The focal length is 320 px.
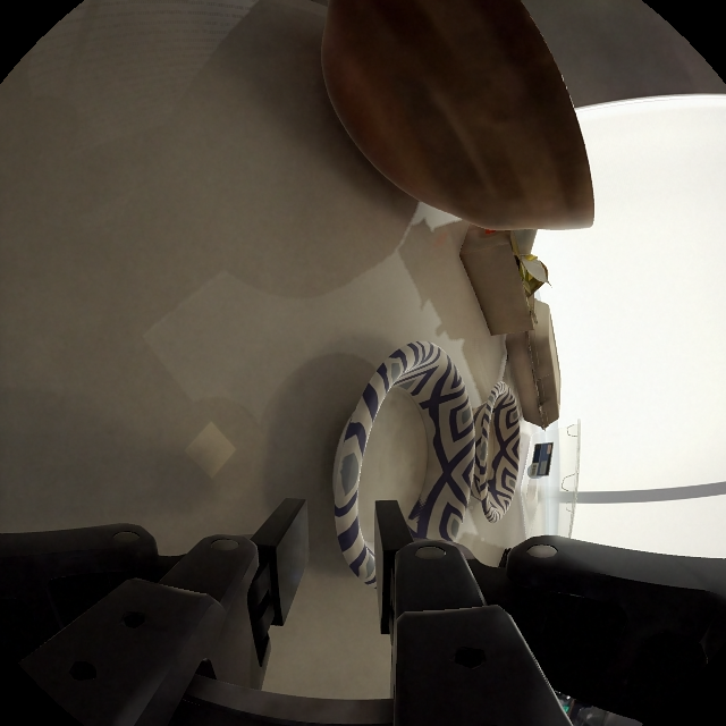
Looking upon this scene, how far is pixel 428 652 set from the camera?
18mm

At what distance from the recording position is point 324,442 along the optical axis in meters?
0.159

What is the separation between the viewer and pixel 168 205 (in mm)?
100

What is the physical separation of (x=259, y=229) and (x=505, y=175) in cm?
13.4

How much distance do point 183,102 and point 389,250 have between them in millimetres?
171

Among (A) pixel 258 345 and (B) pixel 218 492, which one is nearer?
(B) pixel 218 492

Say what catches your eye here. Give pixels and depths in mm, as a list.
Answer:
- beige box (512,309): 358 mm
- large wooden bowl (428,101): 117 mm
- takeaway container (531,374): 450 mm
- clear plastic bin (556,496): 469 mm

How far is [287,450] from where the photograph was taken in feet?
0.461

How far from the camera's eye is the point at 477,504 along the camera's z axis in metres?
0.331

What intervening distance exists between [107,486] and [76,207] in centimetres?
10.0

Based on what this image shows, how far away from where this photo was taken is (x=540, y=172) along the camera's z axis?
0.127 m

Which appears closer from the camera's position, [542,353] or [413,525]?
[413,525]

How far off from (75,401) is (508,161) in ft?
0.705

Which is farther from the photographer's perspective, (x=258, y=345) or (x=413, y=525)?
(x=413, y=525)

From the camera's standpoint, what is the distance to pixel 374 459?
7.35 inches

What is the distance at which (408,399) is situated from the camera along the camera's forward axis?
0.218 metres

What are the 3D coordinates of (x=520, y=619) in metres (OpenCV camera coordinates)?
(0.025, 0.040, 0.033)

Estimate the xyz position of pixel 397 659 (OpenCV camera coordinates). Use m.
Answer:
(0.003, 0.025, 0.018)
